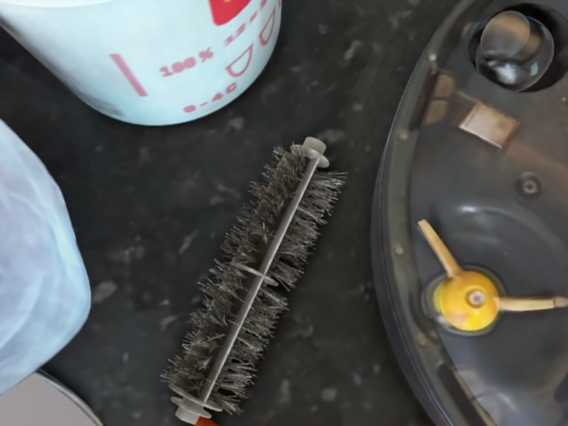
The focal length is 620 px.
> quick check: the dark grey bristle brush located at 198,367 or point 12,352 closer to cam?
(A) point 12,352 (B) the dark grey bristle brush located at 198,367
(A)
> Need depth of point 229,75 from the camera.
(A) 356 millimetres (B) 164 millimetres
(A)
> Would you say point 550,419 or point 284,268 is farther from the camera?
(A) point 284,268 (B) point 550,419
(A)
> How far from the camera would you say point 71,66 is?
(A) 1092 millimetres (B) 472 millimetres (C) 310 millimetres (D) 718 millimetres
(C)
> Find the depth of point 424,248.
(A) 74 millimetres (B) 146 millimetres (C) 37 millimetres (D) 290 millimetres
(D)
> What's the distance to point 513,7 from the camera position?
(A) 309 millimetres (B) 1332 millimetres (C) 642 millimetres (D) 2763 millimetres
(A)
> If you stretched a string from point 229,75 straight to point 550,419, how long would it be?
(A) 241 millimetres (B) 789 millimetres (C) 436 millimetres (D) 1428 millimetres
(A)
